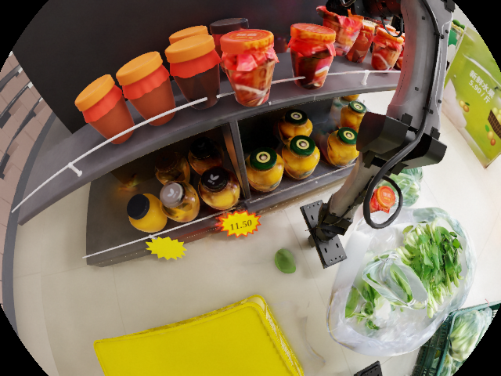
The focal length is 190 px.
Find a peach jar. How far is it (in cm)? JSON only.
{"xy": [217, 189], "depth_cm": 52.2}
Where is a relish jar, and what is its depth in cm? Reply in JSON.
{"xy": [109, 118], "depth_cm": 26.4}
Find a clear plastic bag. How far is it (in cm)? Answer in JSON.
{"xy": [387, 257], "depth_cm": 42.5}
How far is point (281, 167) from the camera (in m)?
0.59
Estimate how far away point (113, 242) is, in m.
0.60
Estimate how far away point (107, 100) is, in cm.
24.1
